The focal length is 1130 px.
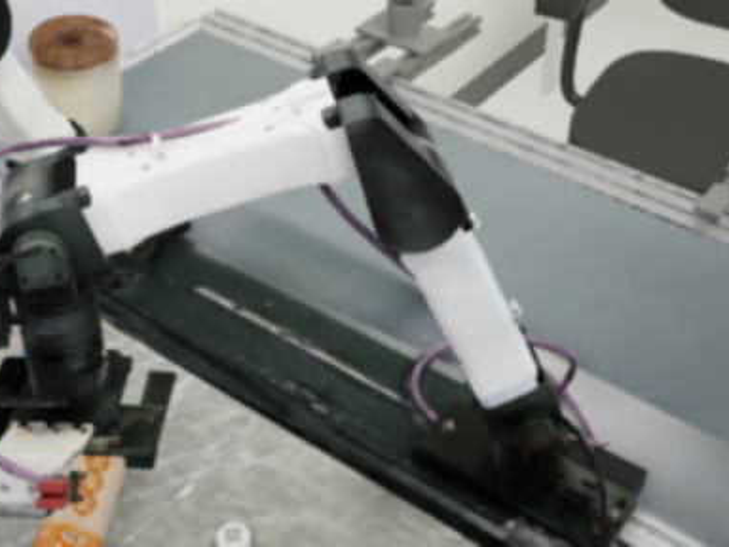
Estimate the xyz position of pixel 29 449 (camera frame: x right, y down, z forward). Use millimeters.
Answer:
(-235, 123, 791)

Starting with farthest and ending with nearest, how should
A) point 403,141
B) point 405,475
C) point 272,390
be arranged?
point 272,390, point 405,475, point 403,141

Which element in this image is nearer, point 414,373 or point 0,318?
point 0,318

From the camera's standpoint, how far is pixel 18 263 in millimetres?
724

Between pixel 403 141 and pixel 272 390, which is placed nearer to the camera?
pixel 403 141

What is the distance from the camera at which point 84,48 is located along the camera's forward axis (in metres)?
1.431

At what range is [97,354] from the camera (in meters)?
0.825

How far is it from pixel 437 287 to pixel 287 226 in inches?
21.44

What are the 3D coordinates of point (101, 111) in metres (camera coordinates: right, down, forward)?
(-0.344, -0.213, 1.474)

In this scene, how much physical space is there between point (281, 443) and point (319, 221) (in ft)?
1.170

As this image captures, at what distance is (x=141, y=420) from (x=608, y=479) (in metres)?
0.444

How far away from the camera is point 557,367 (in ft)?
3.885

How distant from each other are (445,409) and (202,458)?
0.802ft

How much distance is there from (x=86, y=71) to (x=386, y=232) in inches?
30.79

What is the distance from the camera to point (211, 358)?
46.49 inches

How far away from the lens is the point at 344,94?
786 mm

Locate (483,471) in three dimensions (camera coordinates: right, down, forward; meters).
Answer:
(0.110, 0.183, 1.040)

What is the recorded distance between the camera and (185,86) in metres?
1.609

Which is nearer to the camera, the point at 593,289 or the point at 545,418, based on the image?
the point at 545,418

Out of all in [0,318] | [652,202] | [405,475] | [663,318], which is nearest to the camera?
[0,318]

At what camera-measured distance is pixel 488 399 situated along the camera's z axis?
3.024 ft

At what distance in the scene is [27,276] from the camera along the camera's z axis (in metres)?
0.732

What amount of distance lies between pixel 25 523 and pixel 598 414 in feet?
1.843
